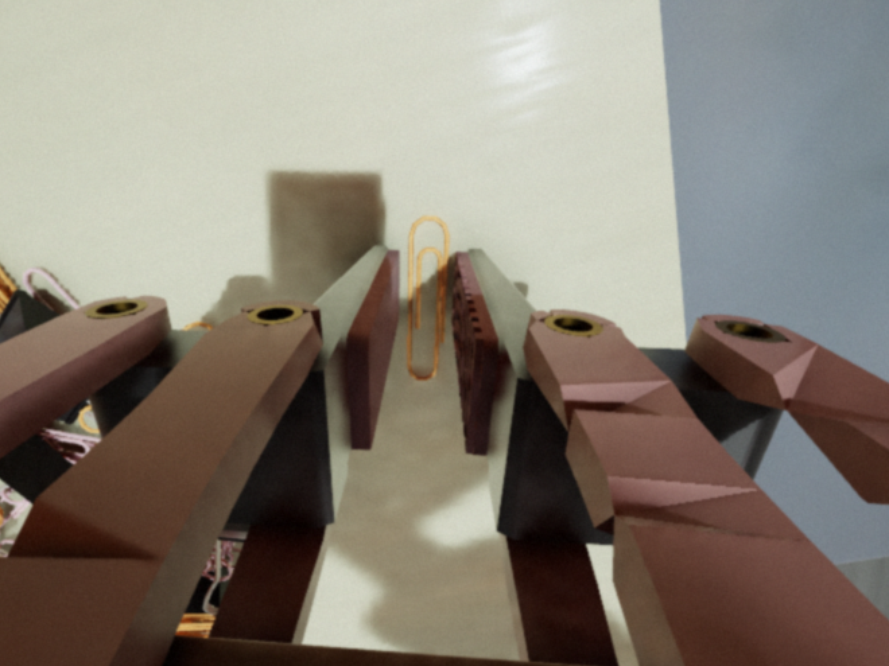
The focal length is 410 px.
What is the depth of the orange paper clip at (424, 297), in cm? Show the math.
Real size ~ 1.0 cm
Edge pixels: (408, 297), (447, 298)
Size in the image = sqrt((447 - 408)**2 + (298 - 297)**2) = 39 px
Depth = focal length * real size / size in the image = 410 * 1.0 / 39 = 10.5 cm
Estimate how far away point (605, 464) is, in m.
0.02
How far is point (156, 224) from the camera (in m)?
0.11
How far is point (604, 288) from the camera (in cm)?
11.0
